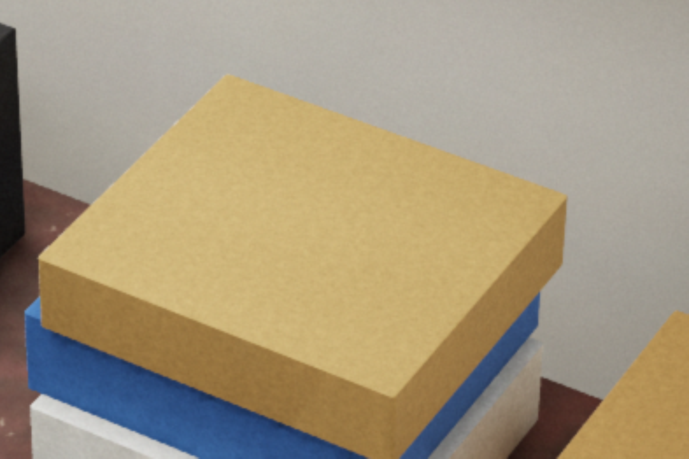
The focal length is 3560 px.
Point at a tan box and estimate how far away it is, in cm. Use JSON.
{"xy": [297, 216], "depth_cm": 167.6}
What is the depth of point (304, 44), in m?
2.02
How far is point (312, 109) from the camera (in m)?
1.74
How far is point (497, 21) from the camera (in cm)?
196.1
